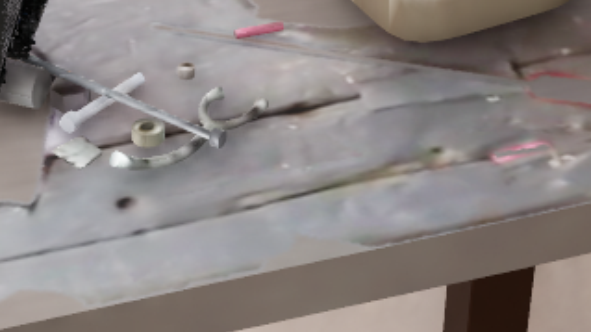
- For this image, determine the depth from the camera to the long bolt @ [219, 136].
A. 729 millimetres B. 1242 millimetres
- A
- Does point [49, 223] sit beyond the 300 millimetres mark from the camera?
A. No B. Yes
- B
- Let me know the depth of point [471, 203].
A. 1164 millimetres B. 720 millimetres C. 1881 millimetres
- B
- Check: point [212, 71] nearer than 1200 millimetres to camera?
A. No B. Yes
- B
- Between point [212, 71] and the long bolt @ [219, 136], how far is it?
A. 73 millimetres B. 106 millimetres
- A
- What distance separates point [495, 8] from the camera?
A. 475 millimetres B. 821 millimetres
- B
